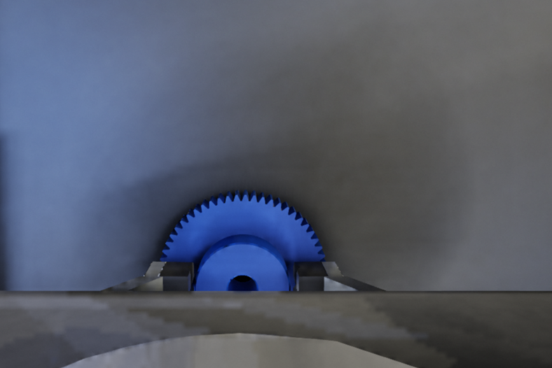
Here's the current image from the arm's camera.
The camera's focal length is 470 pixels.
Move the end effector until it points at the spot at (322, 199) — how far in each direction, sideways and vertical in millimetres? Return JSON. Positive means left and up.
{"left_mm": -30, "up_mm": 28}
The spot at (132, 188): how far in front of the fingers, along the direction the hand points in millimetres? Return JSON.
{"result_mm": 12}
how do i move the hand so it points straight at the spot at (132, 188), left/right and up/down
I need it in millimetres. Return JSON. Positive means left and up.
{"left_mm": 43, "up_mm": 32}
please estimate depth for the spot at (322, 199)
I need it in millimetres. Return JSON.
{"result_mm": 179}
